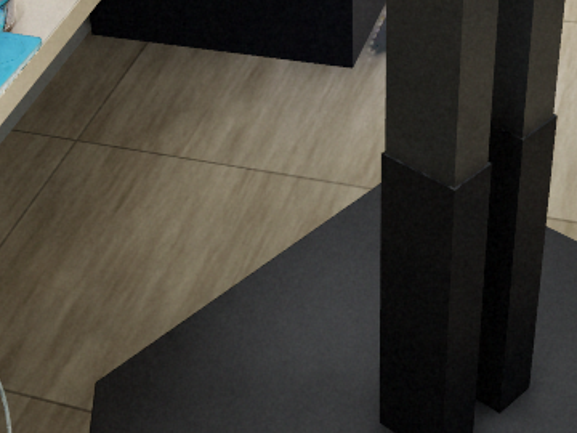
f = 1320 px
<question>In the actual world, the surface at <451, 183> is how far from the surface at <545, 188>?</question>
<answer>16 cm.</answer>
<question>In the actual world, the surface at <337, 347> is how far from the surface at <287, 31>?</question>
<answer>99 cm.</answer>
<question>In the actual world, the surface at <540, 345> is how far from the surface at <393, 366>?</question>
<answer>23 cm.</answer>
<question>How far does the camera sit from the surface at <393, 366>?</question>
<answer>135 cm.</answer>
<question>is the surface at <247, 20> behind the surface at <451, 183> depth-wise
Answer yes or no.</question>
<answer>Yes.</answer>
